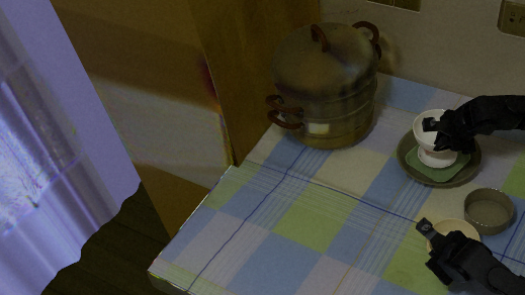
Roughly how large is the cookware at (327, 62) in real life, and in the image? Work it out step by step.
True size ≈ 27.1 cm
Edge pixels: (271, 62), (379, 62)
Size in pixels = 379 - 271 = 108 px
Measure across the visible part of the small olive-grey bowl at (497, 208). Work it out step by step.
True size ≈ 11.3 cm
Edge pixels: (464, 211), (513, 211)
Size in pixels = 513 - 464 = 49 px
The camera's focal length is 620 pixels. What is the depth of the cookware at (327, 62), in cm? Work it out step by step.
Distance from the camera = focal length · true size / size in pixels = 620 · 27.1 / 108 = 155.6 cm
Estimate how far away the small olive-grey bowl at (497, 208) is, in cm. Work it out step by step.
Distance from the camera = focal length · true size / size in pixels = 620 · 11.3 / 49 = 143.0 cm
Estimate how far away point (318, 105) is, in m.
1.51
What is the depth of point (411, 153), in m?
1.62
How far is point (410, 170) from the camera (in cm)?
159.4
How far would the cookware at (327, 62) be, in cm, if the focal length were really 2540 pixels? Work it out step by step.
Distance from the camera = focal length · true size / size in pixels = 2540 · 27.1 / 108 = 637.4 cm
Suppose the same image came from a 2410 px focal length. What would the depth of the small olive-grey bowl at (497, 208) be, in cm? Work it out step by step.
Distance from the camera = focal length · true size / size in pixels = 2410 · 11.3 / 49 = 555.8 cm
